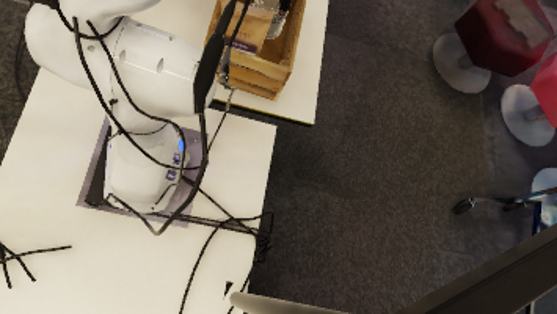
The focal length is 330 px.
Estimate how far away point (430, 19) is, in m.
2.188
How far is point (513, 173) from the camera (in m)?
2.052
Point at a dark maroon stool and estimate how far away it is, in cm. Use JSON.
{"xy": [487, 43], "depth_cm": 175.3}
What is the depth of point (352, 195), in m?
1.758
